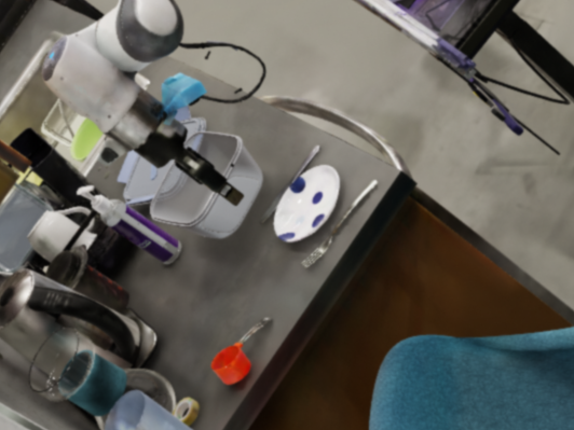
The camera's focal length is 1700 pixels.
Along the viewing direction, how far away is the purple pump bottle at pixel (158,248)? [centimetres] Around 288 centimeters.
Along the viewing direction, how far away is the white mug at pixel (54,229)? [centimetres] Around 295 centimeters.
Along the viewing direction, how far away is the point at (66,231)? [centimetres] Around 295 centimeters.
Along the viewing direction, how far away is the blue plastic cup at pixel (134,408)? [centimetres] Around 258 centimeters.
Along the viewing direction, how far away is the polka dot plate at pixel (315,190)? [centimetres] Around 270 centimeters.
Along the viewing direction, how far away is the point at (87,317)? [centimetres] Around 266 centimeters.
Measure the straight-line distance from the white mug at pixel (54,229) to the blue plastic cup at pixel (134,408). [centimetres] Around 49 centimeters.
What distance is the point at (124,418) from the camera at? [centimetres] Around 258 centimeters.
